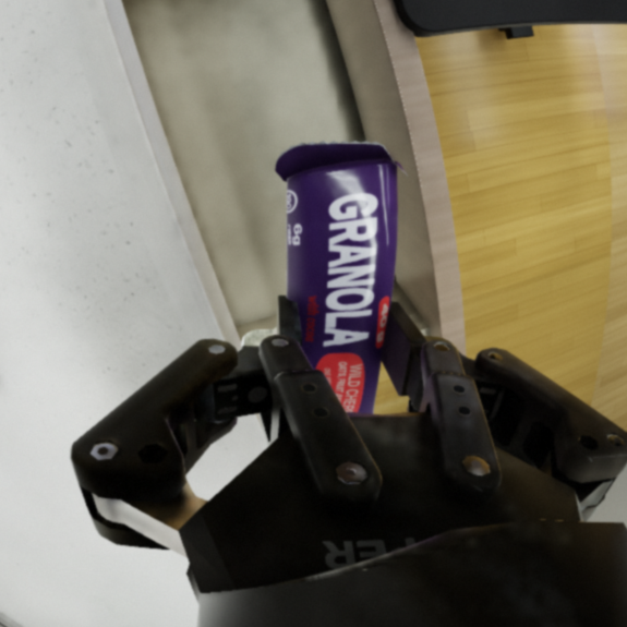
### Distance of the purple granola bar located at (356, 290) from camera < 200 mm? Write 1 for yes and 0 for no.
1

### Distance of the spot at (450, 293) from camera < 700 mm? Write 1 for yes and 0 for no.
1

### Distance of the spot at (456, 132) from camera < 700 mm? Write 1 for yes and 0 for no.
0

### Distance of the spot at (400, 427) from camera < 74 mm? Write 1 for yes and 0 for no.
0

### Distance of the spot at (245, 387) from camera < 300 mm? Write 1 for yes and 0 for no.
1

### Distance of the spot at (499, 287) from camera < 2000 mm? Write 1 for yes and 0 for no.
1

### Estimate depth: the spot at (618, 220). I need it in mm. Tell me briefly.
Depth: 1179 mm.

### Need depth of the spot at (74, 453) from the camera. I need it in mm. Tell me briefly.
Depth: 70 mm.

